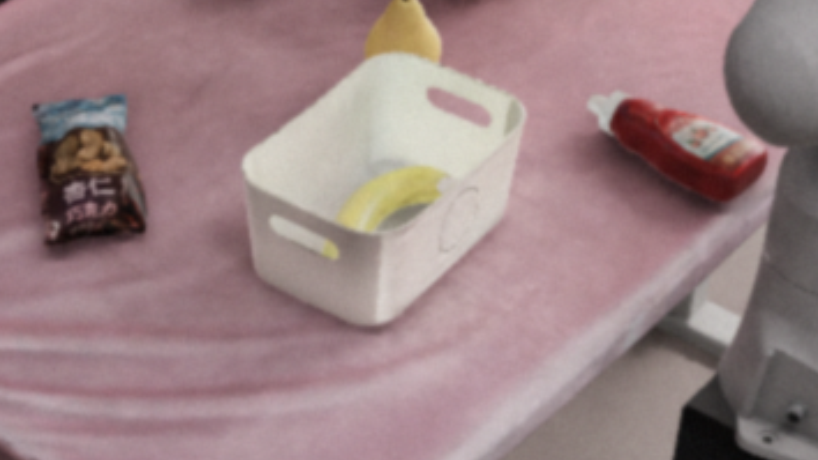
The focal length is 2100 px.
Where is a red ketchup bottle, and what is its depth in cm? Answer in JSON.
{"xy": [694, 156], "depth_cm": 189.0}
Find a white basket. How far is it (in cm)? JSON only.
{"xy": [359, 283], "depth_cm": 170.7}
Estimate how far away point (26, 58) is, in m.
2.026
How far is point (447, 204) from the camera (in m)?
1.726
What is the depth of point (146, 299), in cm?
176.4
